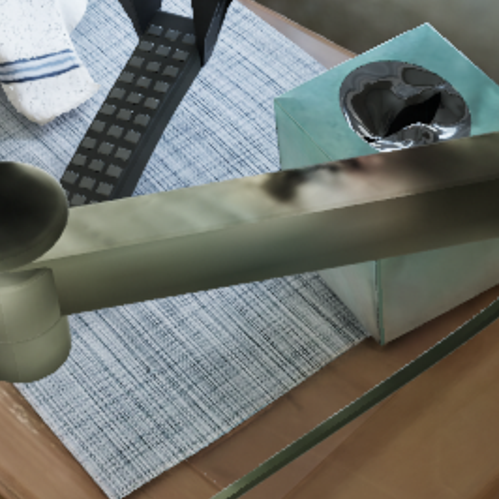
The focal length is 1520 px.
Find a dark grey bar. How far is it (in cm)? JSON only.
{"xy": [143, 79], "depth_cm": 104.8}
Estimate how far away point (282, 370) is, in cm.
94.8
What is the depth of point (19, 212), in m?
0.400
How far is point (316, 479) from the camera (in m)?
0.894
